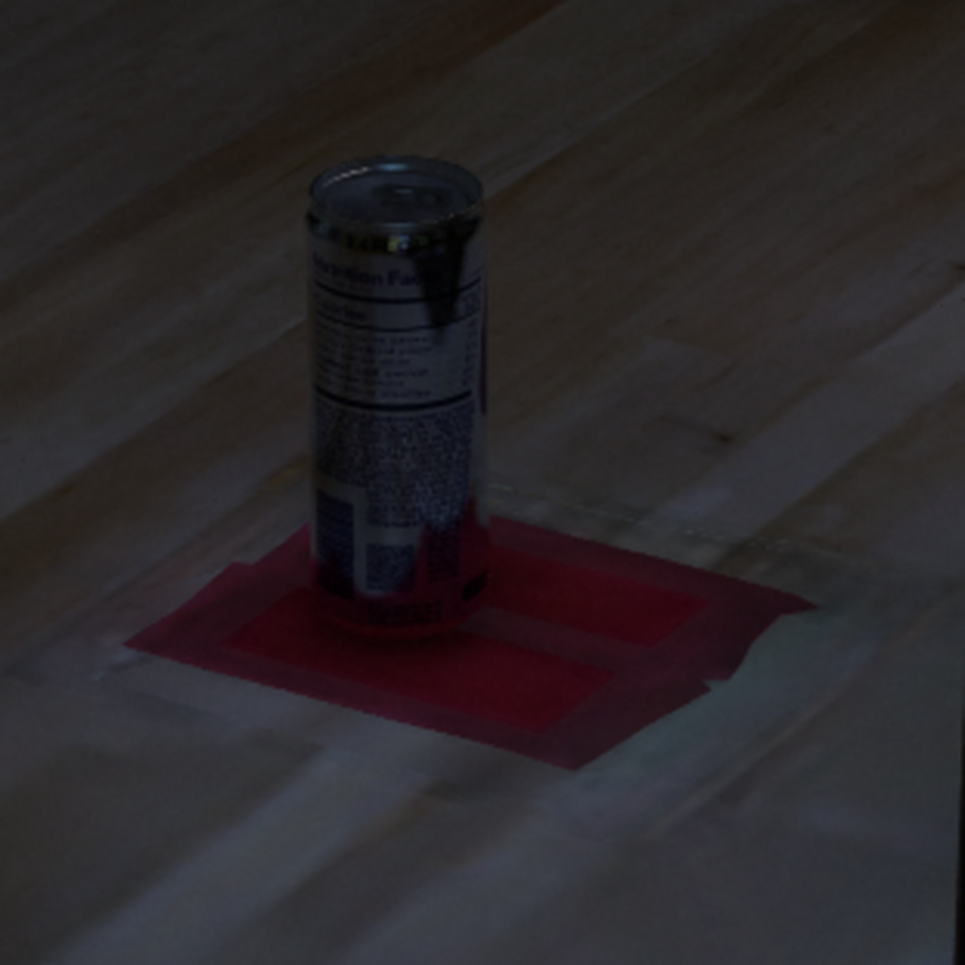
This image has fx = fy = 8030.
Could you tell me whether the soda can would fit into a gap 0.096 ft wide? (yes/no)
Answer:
no
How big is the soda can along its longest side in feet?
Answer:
about 0.5 ft
